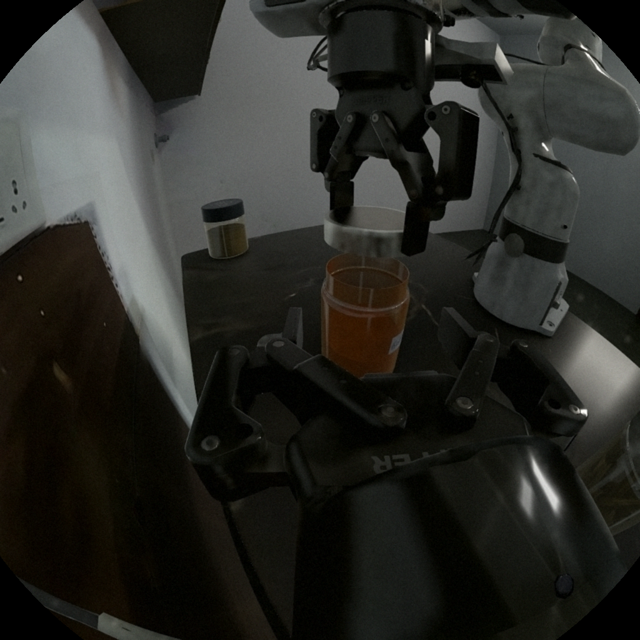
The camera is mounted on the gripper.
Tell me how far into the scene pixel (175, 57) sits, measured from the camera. 613 mm
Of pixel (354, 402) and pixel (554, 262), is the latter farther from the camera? yes
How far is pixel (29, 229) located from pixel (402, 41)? 377 mm
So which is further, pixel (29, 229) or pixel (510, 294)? pixel (510, 294)
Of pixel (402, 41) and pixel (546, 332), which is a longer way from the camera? pixel (546, 332)
